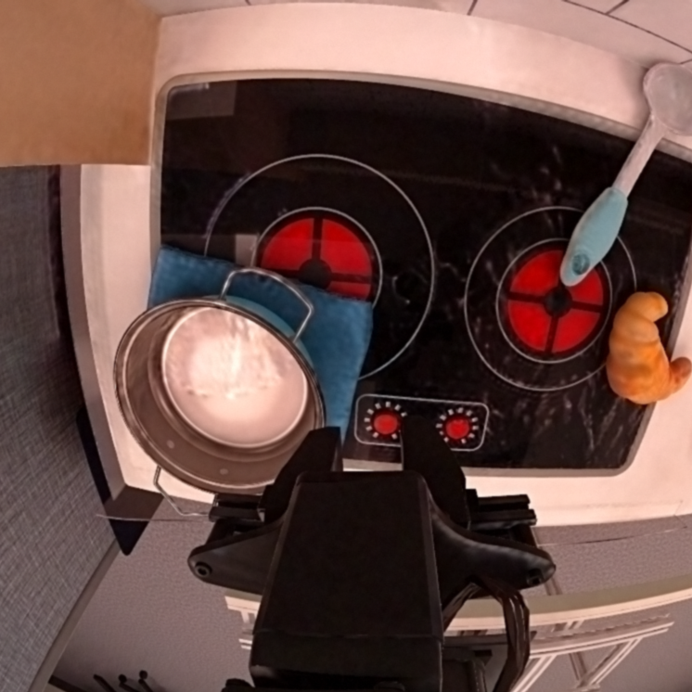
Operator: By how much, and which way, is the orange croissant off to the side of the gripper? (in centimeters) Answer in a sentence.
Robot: The lateral move that lines the hand up with the orange croissant is 12.2 centimetres right.
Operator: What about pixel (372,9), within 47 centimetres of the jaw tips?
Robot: yes
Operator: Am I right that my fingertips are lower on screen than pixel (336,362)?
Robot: Yes.
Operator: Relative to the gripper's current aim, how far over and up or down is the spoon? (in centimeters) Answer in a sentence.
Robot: For the TCP to aim directly at the spoon, the required in-plane correction is 15.6 centimetres right and 15.0 centimetres up.
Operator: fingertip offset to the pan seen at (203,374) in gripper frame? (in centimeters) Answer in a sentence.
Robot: The displacement from the fingertips to the pan seen at (203,374) in the end-effector frame is 8.4 centimetres left, 1.4 centimetres up and 3.9 centimetres forward.
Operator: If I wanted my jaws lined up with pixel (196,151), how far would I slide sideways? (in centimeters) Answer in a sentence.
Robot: The arm's lateral step to align the jaws with pixel (196,151) is 8.0 centimetres left.
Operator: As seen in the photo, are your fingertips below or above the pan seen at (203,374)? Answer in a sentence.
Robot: The fingertips appear below the pan seen at (203,374) in the photo.
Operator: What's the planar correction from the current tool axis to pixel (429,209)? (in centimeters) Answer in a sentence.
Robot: To face pixel (429,209) head-on, the hand should translate 2.4 centimetres right and 8.8 centimetres up.
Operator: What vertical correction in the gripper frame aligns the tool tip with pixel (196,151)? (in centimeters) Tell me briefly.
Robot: Move 11.9 centimetres up.
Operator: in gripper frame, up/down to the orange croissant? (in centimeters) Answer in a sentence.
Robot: From the hand camera's perspective, the orange croissant is offset from the gripper centerline by 3.5 centimetres up.
